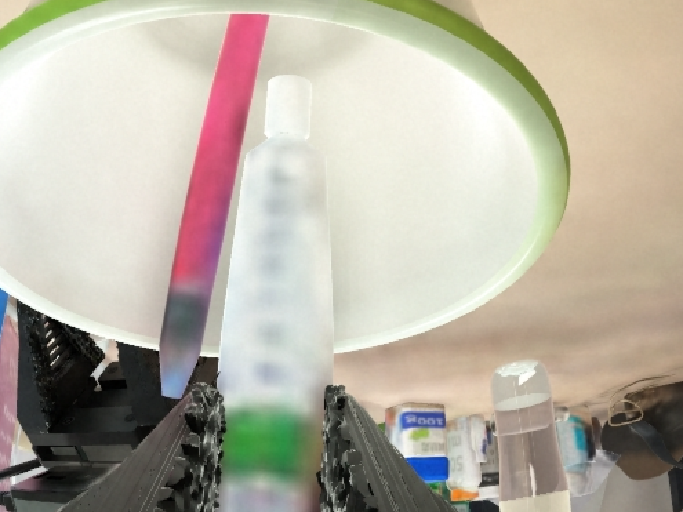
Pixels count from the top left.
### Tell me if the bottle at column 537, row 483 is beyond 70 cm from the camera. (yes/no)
No

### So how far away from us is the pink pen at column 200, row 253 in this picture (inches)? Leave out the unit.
4.4

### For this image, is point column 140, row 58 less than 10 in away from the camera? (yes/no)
Yes

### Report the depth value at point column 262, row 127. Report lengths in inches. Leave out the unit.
5.7

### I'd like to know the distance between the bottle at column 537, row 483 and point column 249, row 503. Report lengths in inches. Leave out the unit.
15.6

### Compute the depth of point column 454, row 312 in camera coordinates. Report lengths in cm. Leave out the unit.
10.7

